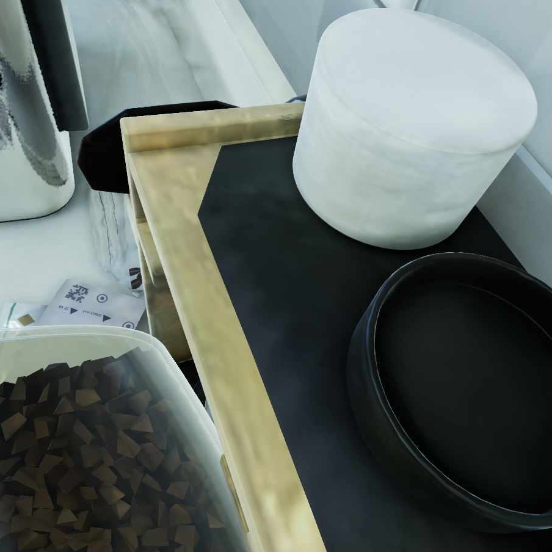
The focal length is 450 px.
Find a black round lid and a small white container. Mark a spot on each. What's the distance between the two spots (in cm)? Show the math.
Black round lid: at (470, 362), depth ≈ 12.3 cm
Small white container: at (447, 118), depth ≈ 11.5 cm
Difference in the image plane ≈ 6.4 cm
Depth difference = 12.3 − 11.5 = 0.8 cm
Total distance = √(difference in the image plane² + depth difference²) = √(6.4² + 0.8²) = 6.4 cm
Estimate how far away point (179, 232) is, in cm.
13.6
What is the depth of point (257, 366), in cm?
11.8
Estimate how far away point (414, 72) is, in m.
0.124
